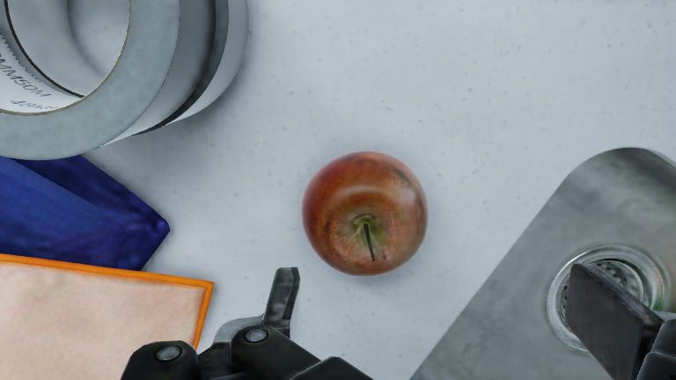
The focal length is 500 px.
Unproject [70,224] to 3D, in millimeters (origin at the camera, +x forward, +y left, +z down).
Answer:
(275, 147, 19)

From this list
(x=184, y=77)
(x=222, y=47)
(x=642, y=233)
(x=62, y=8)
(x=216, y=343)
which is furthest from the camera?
(x=642, y=233)

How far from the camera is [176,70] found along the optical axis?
0.183 m

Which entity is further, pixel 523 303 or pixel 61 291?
pixel 523 303

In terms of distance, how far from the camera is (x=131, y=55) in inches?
6.79

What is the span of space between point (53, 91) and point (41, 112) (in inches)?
1.97

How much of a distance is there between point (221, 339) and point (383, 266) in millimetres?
132

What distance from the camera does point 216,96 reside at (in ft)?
0.872

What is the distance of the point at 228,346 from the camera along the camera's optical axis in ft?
0.389

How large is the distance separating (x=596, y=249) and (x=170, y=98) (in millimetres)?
416

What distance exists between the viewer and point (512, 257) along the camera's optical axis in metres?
0.464

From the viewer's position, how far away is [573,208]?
17.74 inches

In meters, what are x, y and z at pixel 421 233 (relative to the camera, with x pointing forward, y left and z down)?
(0.244, -0.041, 0.021)

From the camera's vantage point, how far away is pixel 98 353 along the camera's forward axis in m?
0.276

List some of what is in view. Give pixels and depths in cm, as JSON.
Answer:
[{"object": "red apple", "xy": [363, 194], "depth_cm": 23.4}]

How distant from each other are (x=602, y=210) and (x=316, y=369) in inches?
16.99

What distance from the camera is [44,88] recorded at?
0.716ft

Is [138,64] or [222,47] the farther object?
[222,47]
